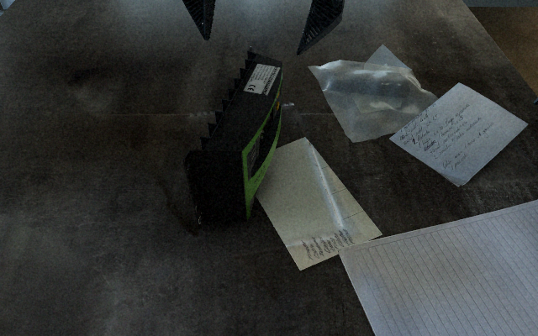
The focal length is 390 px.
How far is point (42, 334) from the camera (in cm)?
34.0
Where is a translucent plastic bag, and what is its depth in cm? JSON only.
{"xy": [370, 96], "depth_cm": 55.4}
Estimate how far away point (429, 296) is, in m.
0.37
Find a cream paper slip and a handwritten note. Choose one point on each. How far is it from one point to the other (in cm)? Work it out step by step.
Cream paper slip: pixel (317, 228), depth ≈ 41.5 cm
Handwritten note: pixel (482, 133), depth ≈ 50.5 cm
Offset across the image ≈ 24.8 cm
Depth offset = 50.5 - 41.5 = 9.0 cm
Straight-line distance = √(offset across the image² + depth offset²) = √(24.8² + 9.0²) = 26.4 cm
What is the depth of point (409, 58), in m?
0.64
